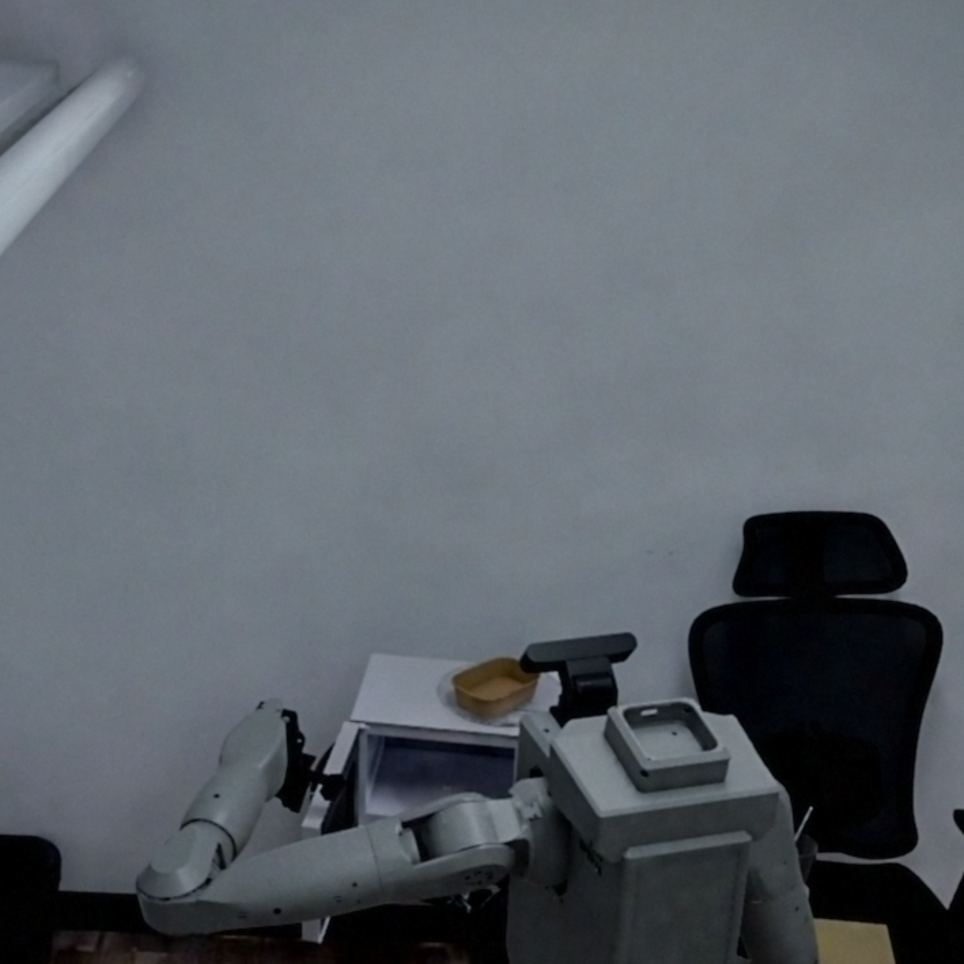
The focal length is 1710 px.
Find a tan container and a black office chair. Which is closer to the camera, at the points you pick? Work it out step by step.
Tan container: at (494, 692), depth ≈ 326.6 cm
Black office chair: at (812, 706), depth ≈ 359.8 cm
Depths: 326.6 < 359.8
Closer to the camera: tan container
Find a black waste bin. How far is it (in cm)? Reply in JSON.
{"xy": [3, 869], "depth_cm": 412.3}
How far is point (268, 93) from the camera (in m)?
3.38
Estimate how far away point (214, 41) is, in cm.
334.2
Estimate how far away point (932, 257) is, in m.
3.43
